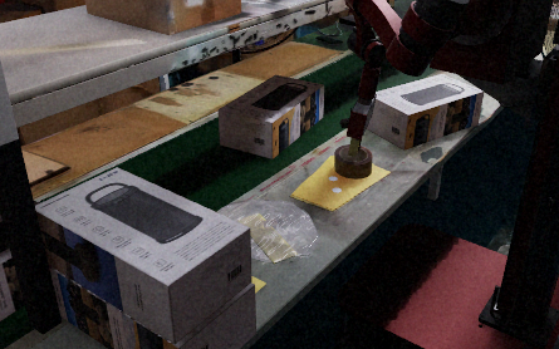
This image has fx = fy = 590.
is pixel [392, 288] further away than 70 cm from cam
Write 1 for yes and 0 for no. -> 1
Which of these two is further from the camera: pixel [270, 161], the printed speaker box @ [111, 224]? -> Pixel [270, 161].
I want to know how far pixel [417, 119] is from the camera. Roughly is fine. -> ~178 cm.
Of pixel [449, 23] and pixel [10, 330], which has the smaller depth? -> Pixel [449, 23].
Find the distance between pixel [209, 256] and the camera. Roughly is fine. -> ~96 cm.
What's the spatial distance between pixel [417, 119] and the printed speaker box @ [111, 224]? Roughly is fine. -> ~106 cm.
